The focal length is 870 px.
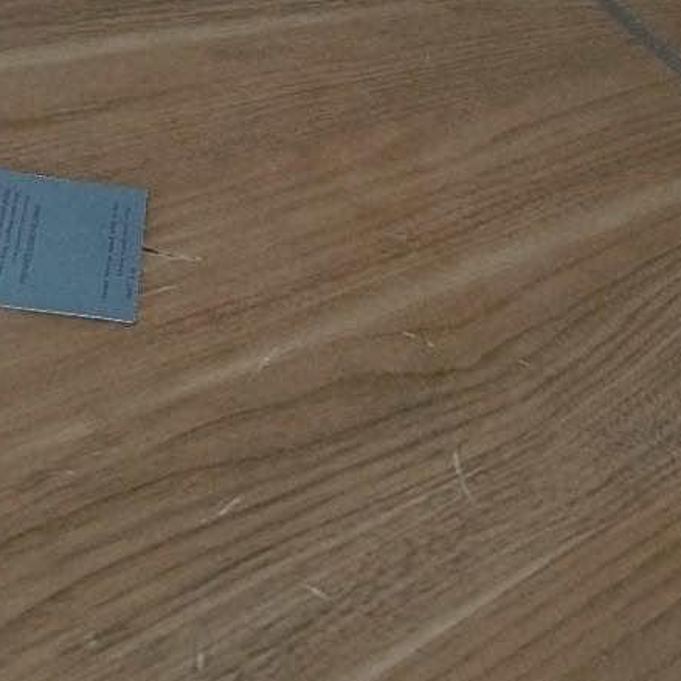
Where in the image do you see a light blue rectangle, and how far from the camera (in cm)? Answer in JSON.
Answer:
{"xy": [42, 245], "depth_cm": 30.3}

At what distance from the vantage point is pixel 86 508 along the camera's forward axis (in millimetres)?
257

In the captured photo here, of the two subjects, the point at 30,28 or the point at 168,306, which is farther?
the point at 30,28

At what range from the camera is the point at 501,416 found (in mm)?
327

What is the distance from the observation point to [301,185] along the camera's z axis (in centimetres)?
36.9

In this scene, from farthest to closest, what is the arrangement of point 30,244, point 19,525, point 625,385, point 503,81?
point 503,81 → point 625,385 → point 30,244 → point 19,525

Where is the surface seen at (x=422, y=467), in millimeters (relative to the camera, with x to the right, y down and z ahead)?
(28, 43, 303)

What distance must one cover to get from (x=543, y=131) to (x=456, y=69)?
5.7cm

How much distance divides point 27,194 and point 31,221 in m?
0.01

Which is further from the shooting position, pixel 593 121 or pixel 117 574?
pixel 593 121

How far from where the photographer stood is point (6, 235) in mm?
300

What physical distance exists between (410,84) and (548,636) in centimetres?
27.5

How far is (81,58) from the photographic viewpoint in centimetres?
37.6

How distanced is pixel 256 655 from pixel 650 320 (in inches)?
9.08

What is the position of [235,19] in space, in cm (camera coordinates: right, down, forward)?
(-5.4, -16.3, 42.8)

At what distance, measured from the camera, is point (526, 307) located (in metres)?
0.37

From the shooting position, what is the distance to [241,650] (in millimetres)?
247

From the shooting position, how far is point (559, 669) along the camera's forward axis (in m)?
0.28
